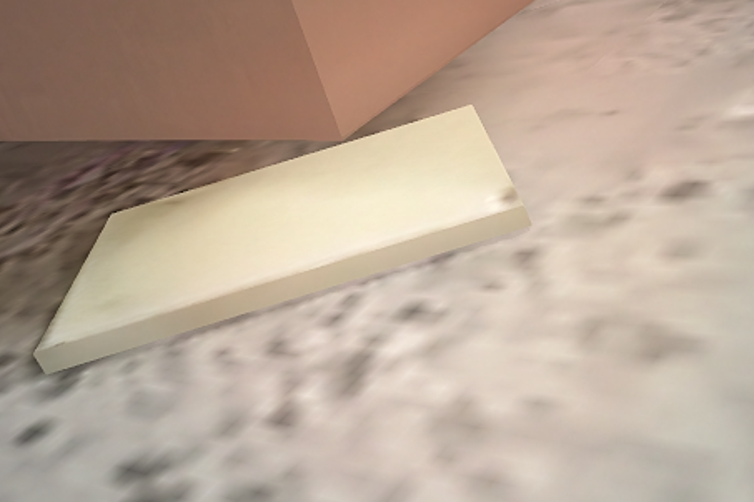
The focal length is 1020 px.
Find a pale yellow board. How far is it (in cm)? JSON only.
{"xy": [453, 187], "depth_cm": 24.7}
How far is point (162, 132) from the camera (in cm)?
37.2
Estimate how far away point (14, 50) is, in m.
0.402
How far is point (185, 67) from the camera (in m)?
0.343
